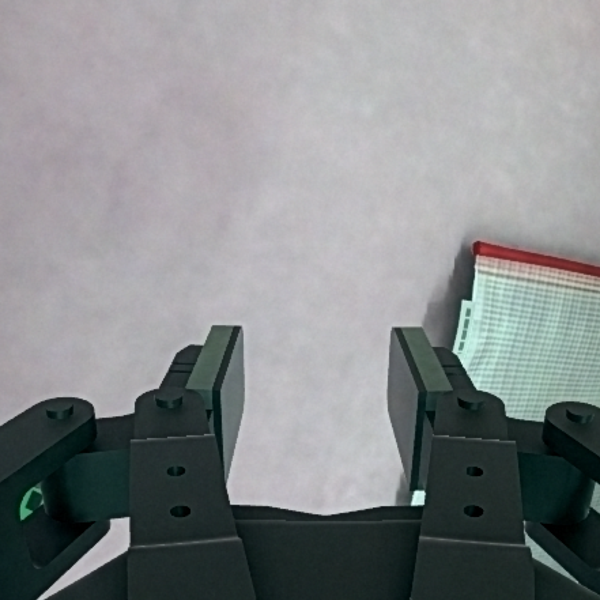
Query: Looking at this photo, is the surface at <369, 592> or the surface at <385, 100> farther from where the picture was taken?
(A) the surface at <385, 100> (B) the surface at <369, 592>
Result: A
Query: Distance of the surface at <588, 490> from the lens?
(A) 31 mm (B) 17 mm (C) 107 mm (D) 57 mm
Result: C
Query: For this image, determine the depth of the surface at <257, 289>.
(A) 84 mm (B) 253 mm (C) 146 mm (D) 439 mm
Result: B
